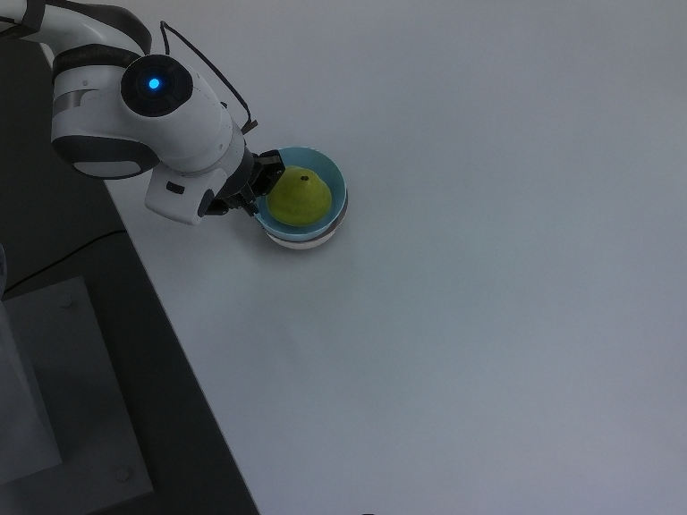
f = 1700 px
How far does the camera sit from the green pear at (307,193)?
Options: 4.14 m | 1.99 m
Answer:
1.99 m
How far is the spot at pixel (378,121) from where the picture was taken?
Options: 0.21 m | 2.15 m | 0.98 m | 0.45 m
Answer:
2.15 m
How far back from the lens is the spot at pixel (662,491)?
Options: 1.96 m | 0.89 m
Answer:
1.96 m
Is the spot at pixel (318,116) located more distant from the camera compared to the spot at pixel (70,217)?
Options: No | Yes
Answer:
No
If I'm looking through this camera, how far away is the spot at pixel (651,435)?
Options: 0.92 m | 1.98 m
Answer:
1.98 m
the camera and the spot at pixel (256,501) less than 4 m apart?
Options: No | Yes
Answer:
Yes
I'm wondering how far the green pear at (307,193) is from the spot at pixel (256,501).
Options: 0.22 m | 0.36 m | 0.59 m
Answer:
0.36 m
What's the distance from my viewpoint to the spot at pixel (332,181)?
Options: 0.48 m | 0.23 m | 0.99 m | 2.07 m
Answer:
2.07 m
